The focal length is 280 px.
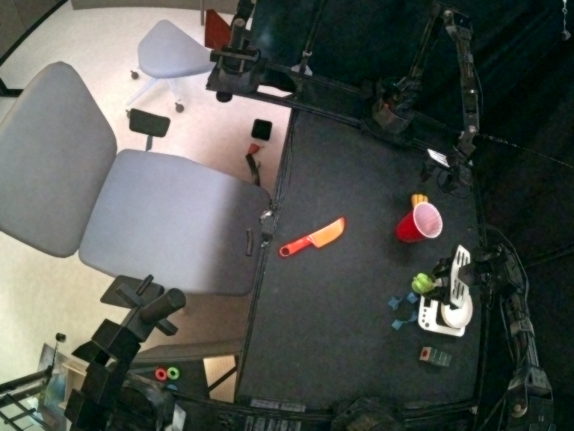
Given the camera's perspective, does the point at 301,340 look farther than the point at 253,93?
No

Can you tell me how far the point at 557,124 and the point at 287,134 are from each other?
0.875 meters

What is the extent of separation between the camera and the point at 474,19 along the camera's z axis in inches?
21.81

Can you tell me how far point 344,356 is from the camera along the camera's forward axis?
59.8 centimetres

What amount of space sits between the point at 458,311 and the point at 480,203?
439 millimetres

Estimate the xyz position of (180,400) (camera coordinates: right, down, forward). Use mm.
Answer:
(-229, 398, 472)

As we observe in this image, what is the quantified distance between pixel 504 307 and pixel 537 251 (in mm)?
206

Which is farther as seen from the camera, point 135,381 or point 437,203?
point 437,203

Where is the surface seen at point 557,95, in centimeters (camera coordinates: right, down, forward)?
(85.7, -37.9, 51.1)

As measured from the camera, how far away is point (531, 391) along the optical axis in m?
0.215

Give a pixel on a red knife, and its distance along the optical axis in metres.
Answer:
[326,232], 0.700 metres

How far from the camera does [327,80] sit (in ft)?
2.947

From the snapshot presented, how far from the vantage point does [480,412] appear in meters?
0.567

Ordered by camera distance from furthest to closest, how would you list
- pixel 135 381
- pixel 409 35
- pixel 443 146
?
pixel 443 146 → pixel 409 35 → pixel 135 381

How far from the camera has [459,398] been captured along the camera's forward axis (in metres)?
0.600

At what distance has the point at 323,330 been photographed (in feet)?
2.011

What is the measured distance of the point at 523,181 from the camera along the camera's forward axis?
2.189 ft

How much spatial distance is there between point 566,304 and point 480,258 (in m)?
0.377
